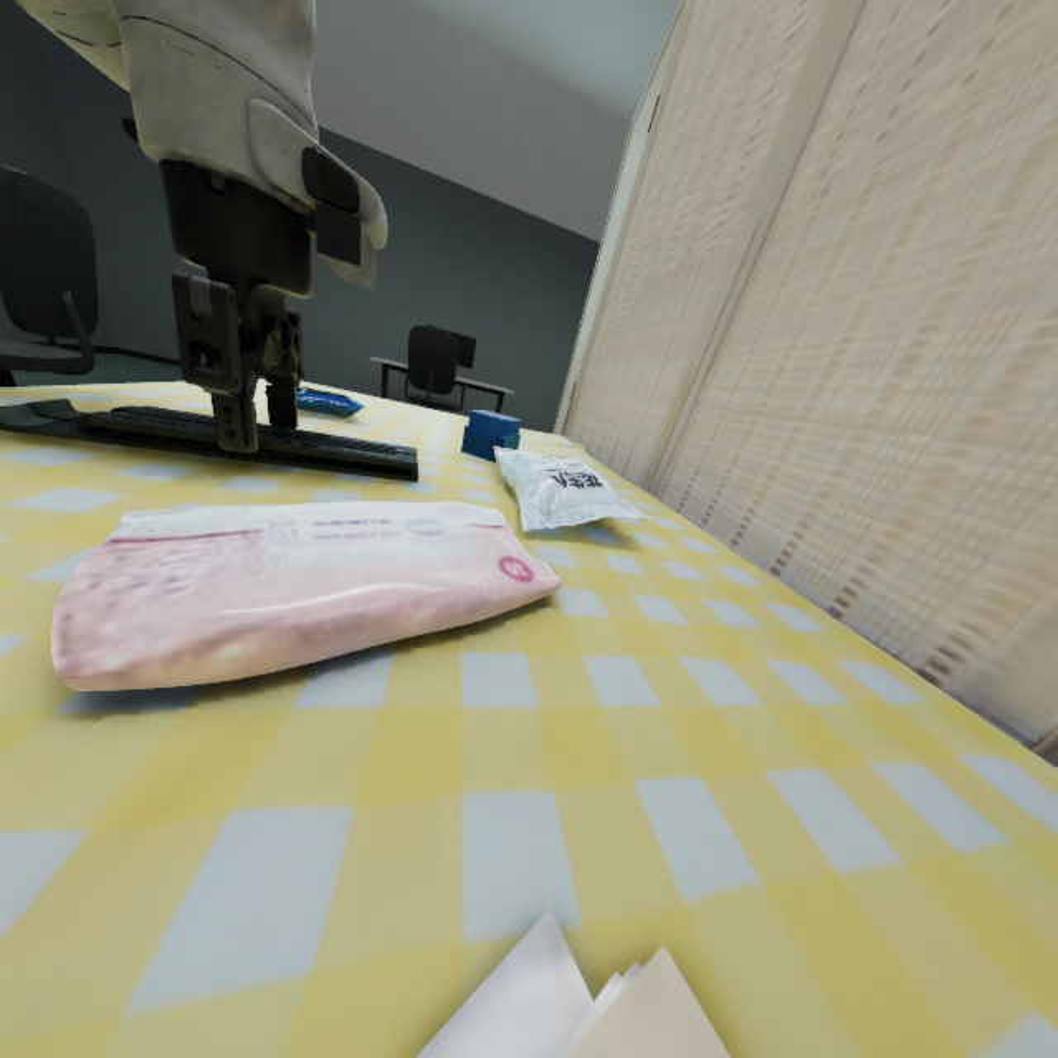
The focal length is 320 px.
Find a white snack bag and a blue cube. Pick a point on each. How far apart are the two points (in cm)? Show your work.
White snack bag: pixel (534, 481), depth ≈ 29.7 cm
Blue cube: pixel (478, 437), depth ≈ 44.7 cm
Gap across the image ≈ 11.2 cm
Depth gap = 44.7 − 29.7 = 15.0 cm
Total distance = √(gap across the image² + depth gap²) = √(11.2² + 15.0²) = 18.7 cm
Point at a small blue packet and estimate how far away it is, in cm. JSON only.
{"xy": [331, 400], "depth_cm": 46.1}
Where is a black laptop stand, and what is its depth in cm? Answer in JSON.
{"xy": [290, 448], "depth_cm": 26.3}
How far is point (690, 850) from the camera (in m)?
0.09
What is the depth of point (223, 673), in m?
0.10
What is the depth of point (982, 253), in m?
0.22
